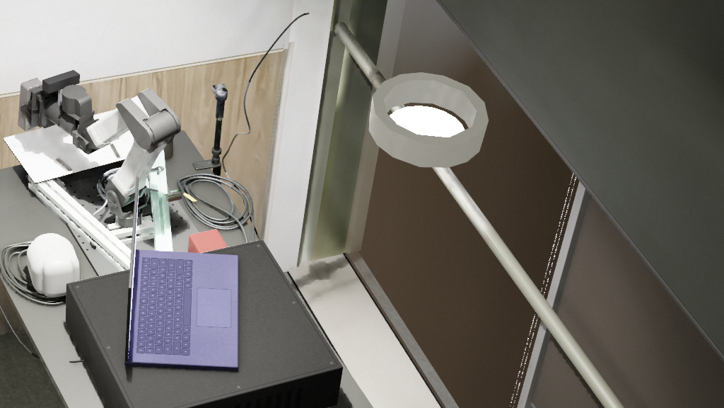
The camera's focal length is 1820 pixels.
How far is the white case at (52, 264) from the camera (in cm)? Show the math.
Real size: about 11.6 cm
Edge pixels: (29, 271), (77, 258)
Size in the image = sqrt((77 - 29)^2 + (271 - 258)^2) = 50 px
Distance = focal length * real size / size in the image = 1820 * 11.6 / 50 = 422.2 cm
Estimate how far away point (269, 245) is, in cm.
561.6
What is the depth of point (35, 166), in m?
4.407
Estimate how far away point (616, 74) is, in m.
3.900
